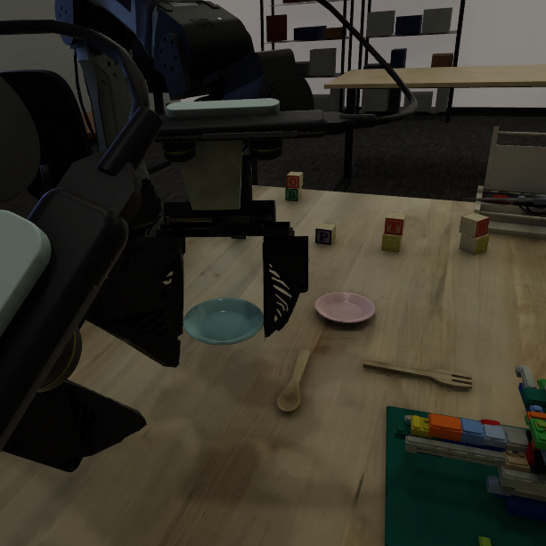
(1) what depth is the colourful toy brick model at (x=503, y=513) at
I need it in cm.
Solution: 44.1 cm
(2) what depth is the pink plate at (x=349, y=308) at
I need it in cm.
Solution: 71.6 cm
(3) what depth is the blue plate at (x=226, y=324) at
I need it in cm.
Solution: 49.6 cm
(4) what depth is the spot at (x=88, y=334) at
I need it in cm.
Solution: 66.0 cm
